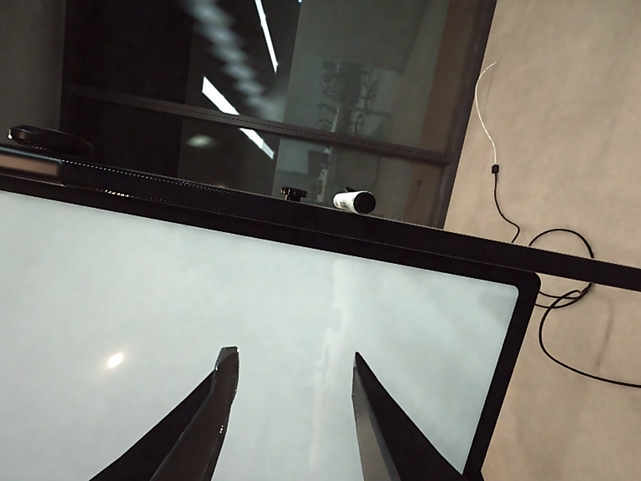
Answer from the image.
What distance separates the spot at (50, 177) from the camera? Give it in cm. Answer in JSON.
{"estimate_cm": 20.9}

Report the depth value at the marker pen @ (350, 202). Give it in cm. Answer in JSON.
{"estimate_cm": 19.0}

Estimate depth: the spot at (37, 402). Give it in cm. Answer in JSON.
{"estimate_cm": 25.5}

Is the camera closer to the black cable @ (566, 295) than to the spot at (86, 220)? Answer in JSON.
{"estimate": false}

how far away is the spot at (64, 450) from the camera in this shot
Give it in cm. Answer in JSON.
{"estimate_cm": 26.4}

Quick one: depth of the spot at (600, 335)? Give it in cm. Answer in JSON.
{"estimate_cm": 78.2}

